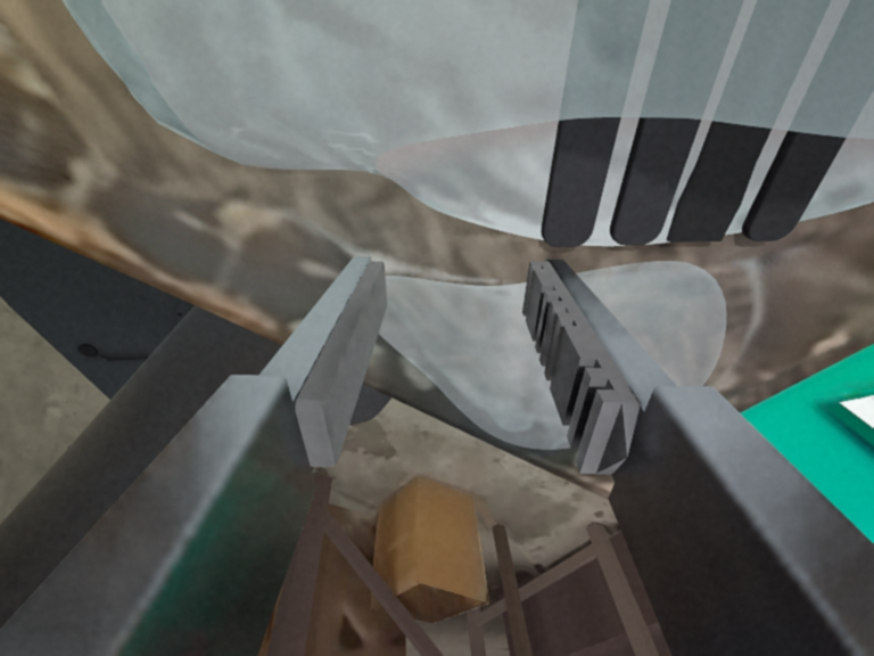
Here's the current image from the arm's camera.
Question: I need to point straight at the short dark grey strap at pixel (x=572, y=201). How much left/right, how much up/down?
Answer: Right 3.7 cm, up 0.8 cm.

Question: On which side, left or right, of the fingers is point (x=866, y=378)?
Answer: Right.

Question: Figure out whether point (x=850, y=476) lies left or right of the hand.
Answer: Right.

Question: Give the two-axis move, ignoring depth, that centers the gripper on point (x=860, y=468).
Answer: Right 16.7 cm, down 9.2 cm.

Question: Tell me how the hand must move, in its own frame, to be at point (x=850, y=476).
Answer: Right 16.4 cm, down 9.5 cm, forward 2.7 cm.

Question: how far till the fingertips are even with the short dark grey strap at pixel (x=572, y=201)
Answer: Approximately 4.7 cm.

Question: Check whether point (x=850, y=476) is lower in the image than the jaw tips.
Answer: Yes.

